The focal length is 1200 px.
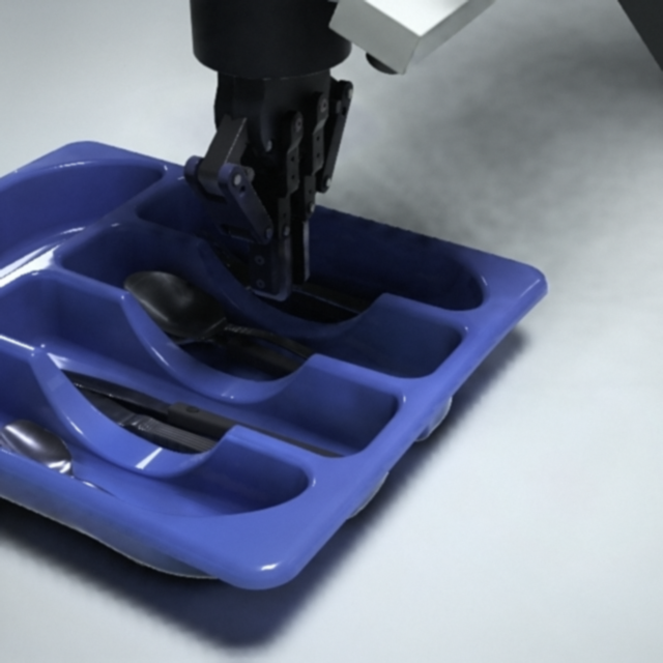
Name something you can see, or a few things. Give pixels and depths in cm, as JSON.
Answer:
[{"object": "silver cutlery", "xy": [197, 308], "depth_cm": 69.3}]

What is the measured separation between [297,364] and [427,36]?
22.2 cm

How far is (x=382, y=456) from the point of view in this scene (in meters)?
0.526

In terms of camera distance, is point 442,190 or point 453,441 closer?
point 453,441

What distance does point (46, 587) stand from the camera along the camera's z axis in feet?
1.728

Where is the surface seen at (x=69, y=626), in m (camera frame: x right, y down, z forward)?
(-0.111, 0.125, 0.508)

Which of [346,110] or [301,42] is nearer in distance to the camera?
[301,42]

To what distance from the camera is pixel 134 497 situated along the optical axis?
57.2cm

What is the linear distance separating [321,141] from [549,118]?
40.2 centimetres

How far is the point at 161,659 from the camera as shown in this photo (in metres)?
0.493

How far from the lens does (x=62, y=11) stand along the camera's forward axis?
3.874ft

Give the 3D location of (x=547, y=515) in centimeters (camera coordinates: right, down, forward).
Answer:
(10.2, 8.6, 56.4)

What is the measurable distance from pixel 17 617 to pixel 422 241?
310mm

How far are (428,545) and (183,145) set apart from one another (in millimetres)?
466

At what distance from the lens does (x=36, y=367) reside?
0.596 metres

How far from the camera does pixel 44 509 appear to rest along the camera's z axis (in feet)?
1.813

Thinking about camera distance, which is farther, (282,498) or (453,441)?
(453,441)

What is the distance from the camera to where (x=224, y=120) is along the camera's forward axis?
55.3cm
